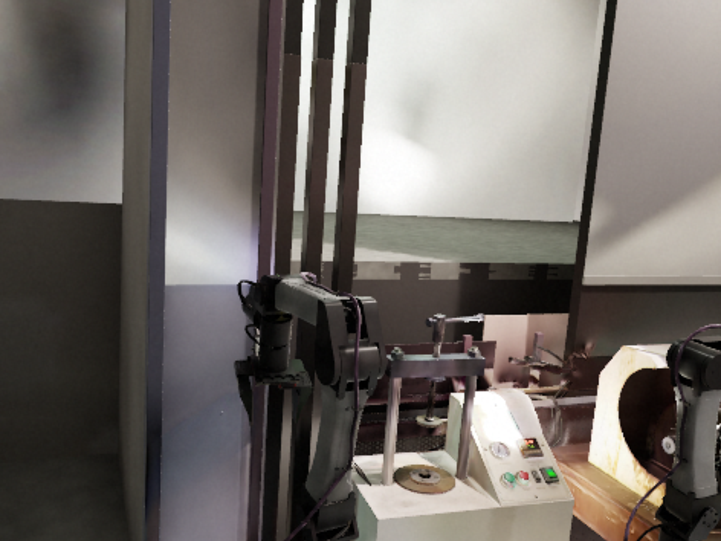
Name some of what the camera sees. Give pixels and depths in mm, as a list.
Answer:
- heat press machine (512,442): 1565 mm

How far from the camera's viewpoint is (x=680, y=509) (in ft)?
3.91

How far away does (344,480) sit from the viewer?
42.02 inches

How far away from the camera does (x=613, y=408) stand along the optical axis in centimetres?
172.5

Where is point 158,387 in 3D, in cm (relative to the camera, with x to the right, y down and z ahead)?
(-41.0, 23.7, 138.7)

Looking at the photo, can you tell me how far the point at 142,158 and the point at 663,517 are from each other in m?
1.74

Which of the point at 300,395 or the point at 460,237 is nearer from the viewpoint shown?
the point at 300,395

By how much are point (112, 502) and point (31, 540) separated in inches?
14.58

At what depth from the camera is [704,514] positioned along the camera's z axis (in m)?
1.17

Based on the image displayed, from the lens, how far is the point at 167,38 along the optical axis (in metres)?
1.28

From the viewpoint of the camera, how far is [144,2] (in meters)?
2.14

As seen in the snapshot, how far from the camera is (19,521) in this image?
2690mm

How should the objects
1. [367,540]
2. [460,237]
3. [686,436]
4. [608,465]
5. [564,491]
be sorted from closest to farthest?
[686,436] → [367,540] → [564,491] → [608,465] → [460,237]

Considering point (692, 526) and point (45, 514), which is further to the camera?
point (45, 514)

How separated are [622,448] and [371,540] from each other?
2.315ft

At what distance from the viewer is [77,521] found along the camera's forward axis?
8.924 feet

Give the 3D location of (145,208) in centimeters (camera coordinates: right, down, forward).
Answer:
(-64.3, -18.5, 204.9)

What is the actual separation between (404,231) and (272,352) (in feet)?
5.35
